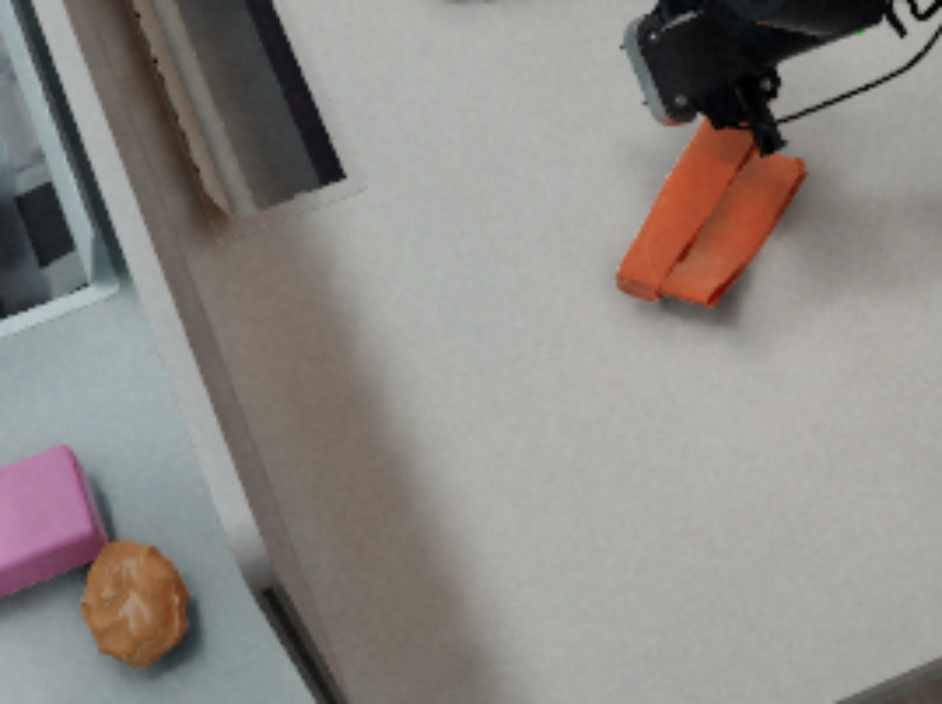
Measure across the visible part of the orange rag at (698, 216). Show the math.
Physical size ≈ 8.3 cm
Opposite edges: (659, 193), (755, 251)
Size in pixels = √((755 − 659)² + (251 − 193)²) = 112 px
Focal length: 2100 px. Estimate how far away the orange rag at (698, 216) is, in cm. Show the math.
Depth = focal length × physical size ÷ size in pixels = 2100 × 8.3 ÷ 112 = 155.6 cm
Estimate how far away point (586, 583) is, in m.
1.433
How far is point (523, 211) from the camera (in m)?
1.561
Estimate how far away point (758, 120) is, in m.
1.468
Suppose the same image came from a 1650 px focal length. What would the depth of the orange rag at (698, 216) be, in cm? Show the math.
Depth = focal length × physical size ÷ size in pixels = 1650 × 8.3 ÷ 112 = 122.3 cm
